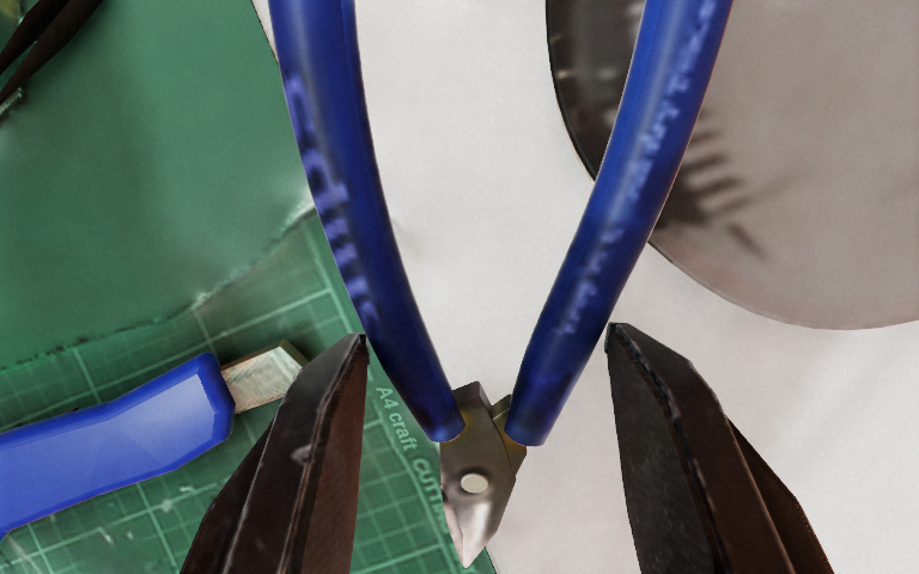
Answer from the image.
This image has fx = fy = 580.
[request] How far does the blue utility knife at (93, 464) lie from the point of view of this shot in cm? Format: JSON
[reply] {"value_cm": 20.2}
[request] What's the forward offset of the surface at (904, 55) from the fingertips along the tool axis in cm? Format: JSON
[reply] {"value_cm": 5.8}
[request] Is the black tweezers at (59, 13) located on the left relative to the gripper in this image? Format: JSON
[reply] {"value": true}
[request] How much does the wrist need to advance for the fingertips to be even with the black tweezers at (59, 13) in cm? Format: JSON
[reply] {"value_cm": 12.7}
